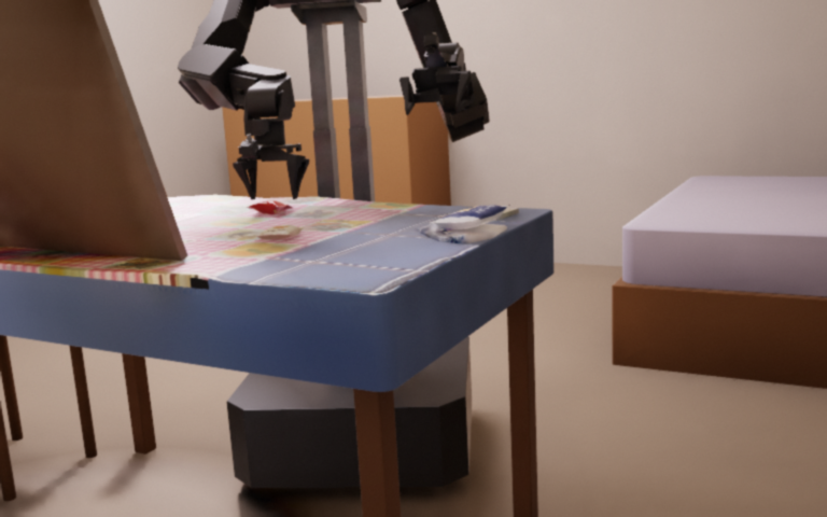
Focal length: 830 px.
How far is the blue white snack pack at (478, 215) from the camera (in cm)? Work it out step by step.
Real size ≈ 12.8 cm
Opposite edges: (439, 226), (505, 208)
Size in pixels = √((505 − 439)² + (226 − 208)²) = 68 px
Depth = focal length × real size ÷ size in pixels = 830 × 12.8 ÷ 68 = 156.2 cm
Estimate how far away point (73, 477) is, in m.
2.289
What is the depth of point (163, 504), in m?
2.113
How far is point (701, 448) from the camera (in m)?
2.260
